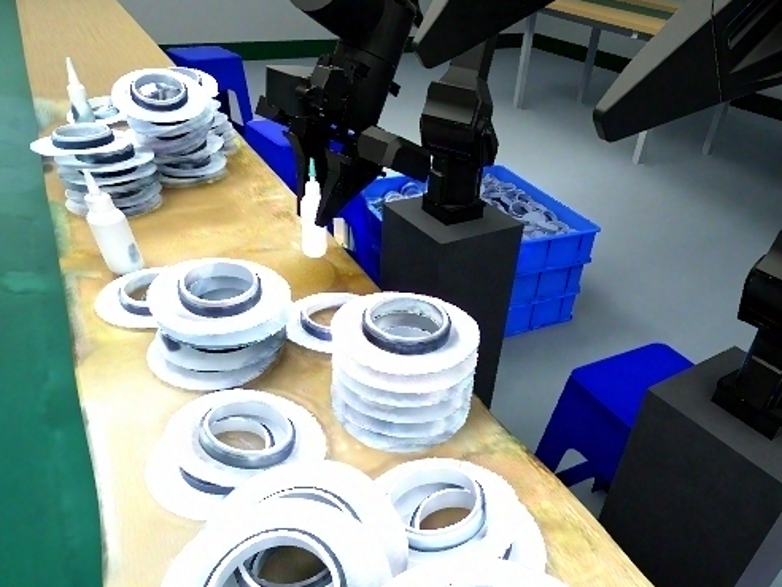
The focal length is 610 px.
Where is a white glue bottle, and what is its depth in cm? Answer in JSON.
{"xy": [315, 242], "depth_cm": 59.4}
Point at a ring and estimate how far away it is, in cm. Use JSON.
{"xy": [191, 452], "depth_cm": 41.7}
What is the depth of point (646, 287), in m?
2.068
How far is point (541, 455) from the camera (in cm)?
104.7
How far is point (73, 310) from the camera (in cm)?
58.2
